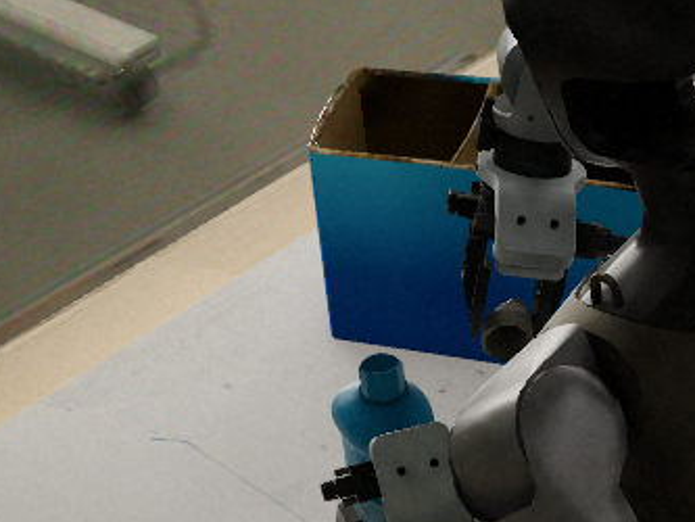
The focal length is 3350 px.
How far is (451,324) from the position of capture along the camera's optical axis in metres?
2.311

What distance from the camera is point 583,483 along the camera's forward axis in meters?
1.700

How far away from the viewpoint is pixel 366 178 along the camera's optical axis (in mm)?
2265

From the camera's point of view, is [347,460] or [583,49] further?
[347,460]

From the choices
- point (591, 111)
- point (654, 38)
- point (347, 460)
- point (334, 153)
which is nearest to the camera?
point (654, 38)

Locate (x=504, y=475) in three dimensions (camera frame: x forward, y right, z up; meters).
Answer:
(1.711, 0.080, -0.109)

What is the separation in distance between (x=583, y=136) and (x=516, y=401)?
0.487ft

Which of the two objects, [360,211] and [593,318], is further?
[360,211]

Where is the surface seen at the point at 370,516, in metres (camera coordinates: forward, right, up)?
(2.043, 0.014, -0.156)

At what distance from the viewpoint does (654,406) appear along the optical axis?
172.2cm

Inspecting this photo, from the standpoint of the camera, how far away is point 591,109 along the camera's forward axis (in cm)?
178.4

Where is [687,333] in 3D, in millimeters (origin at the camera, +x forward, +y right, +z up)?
(1722, 174, -37)

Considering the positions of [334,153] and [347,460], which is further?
[334,153]

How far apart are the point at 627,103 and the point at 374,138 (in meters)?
0.582

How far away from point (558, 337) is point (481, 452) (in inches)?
2.91

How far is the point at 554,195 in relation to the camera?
2.010 meters

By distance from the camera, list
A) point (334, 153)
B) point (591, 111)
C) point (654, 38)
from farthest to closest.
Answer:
point (334, 153) → point (591, 111) → point (654, 38)

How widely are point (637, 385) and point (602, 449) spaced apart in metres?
0.040

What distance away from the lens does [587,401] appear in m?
1.713

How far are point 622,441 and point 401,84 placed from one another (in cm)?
65.6

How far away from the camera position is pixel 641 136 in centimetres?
178.0

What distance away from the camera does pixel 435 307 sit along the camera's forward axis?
2308mm

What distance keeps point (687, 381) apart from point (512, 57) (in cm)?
34.7
